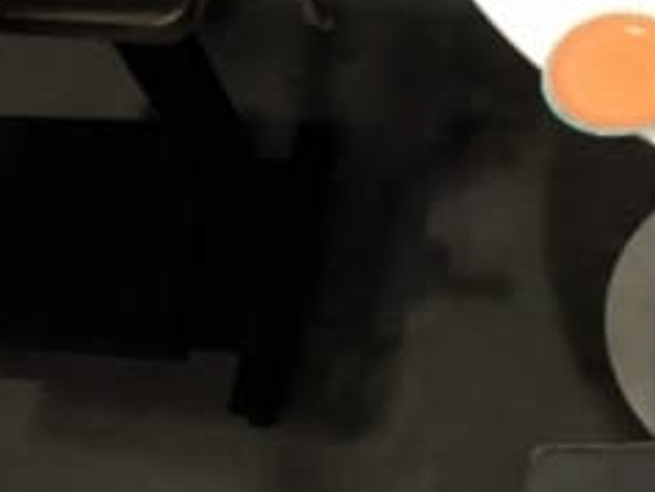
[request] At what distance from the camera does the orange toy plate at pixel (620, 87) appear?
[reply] The camera is 0.68 m from the orange toy plate at pixel (620, 87).
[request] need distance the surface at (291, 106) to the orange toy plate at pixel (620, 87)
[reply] They're about 1.49 m apart.
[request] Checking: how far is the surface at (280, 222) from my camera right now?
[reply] Its depth is about 1.74 m.
